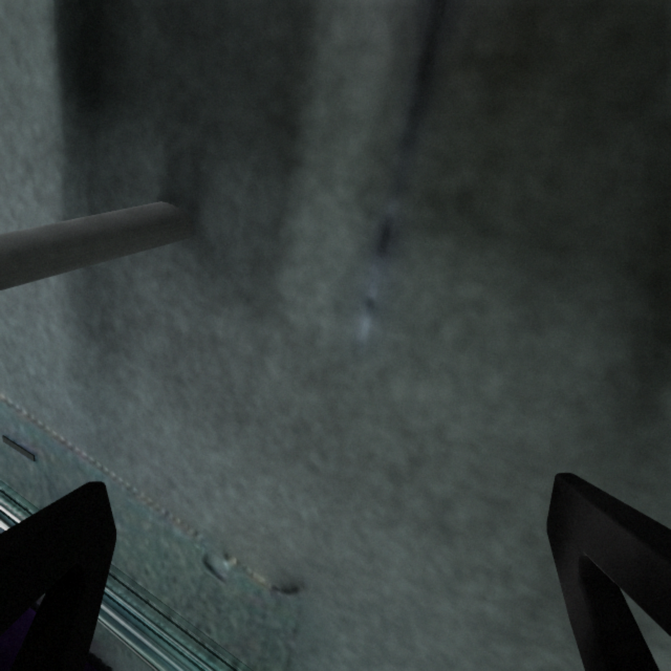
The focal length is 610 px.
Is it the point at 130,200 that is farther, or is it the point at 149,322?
the point at 149,322

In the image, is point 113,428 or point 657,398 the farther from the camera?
point 113,428

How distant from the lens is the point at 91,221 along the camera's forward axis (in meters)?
0.61

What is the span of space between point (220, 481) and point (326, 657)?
277mm

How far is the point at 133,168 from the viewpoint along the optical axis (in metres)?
0.71

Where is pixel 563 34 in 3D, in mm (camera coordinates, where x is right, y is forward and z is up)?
(162, 432, 214)

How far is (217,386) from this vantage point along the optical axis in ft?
2.49

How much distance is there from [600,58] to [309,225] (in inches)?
11.39

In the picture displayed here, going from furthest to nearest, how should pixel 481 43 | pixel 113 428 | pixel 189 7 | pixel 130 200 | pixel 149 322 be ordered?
pixel 113 428, pixel 149 322, pixel 130 200, pixel 189 7, pixel 481 43

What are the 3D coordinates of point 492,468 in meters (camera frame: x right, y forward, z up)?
(0.150, 0.581, -0.127)

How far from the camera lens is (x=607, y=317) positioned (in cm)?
47.8

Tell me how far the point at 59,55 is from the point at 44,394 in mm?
535

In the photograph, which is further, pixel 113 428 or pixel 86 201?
pixel 113 428

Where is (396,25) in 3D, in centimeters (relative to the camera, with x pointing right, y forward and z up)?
(5.0, 49.3, 25.2)

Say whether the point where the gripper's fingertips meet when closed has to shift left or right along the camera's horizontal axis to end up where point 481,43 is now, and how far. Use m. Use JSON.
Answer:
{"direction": "right", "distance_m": 0.112}

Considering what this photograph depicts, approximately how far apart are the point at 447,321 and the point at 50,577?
0.49m

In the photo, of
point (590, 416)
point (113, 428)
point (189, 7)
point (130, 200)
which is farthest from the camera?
point (113, 428)

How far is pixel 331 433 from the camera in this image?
2.228 ft

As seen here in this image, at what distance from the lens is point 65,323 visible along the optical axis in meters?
0.90

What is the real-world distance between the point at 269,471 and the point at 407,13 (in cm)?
52.5

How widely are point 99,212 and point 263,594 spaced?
56.2 centimetres

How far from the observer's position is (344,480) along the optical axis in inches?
27.26

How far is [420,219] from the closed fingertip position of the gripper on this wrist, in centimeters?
44.9

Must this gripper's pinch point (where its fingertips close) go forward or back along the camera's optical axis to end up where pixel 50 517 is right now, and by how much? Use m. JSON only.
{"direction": "back", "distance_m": 0.021}

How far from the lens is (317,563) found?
765 millimetres

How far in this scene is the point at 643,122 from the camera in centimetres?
42.3

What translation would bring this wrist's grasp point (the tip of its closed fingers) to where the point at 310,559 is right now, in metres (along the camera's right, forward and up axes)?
(-0.030, 0.654, -0.252)
